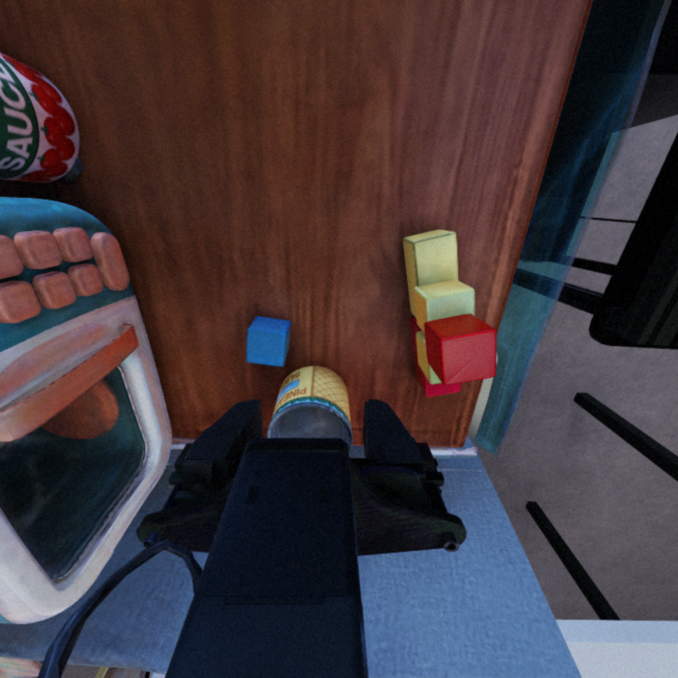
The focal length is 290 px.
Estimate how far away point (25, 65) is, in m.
0.17
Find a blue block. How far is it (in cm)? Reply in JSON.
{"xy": [265, 329], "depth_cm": 21.3}
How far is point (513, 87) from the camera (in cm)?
17.7
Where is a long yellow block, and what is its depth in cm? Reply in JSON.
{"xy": [440, 246], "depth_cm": 18.7}
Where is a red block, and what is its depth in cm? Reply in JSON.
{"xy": [463, 360], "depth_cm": 15.5}
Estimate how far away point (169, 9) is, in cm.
16.3
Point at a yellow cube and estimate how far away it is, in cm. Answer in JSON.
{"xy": [433, 304], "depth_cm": 17.3}
